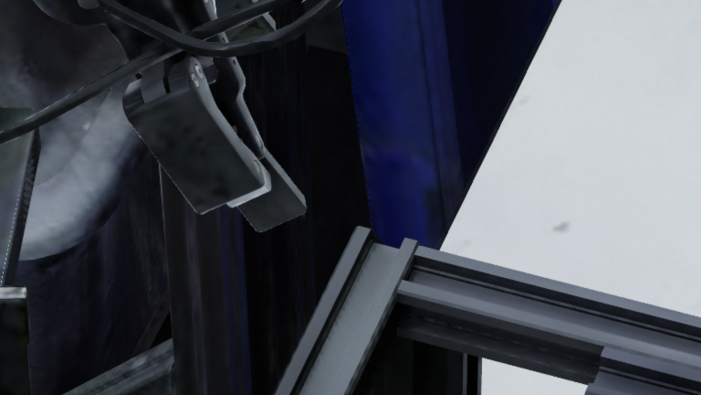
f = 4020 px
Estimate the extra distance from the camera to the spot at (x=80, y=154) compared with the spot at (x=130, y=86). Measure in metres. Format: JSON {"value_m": 1.18}
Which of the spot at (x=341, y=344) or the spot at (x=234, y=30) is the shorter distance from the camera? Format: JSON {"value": "spot at (x=341, y=344)"}
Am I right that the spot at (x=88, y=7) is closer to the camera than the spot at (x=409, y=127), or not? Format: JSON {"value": true}
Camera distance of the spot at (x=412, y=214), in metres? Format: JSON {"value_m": 2.56}
